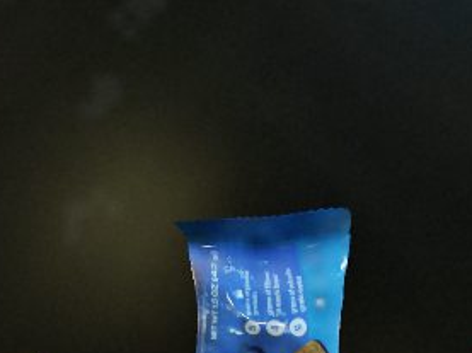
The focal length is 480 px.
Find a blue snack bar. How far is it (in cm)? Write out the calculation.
Pixel: (275, 300)
Opposite edges: (198, 332), (338, 320)
Span in the image = √((338 − 198)² + (332 − 320)²) = 141 px
Physical span ≈ 4.0 cm
Depth = focal length × physical span / span in the image = 480 × 4.0 / 141 = 13.6 cm
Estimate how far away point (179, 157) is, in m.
0.180
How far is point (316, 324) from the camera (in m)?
0.133
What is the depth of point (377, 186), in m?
0.184
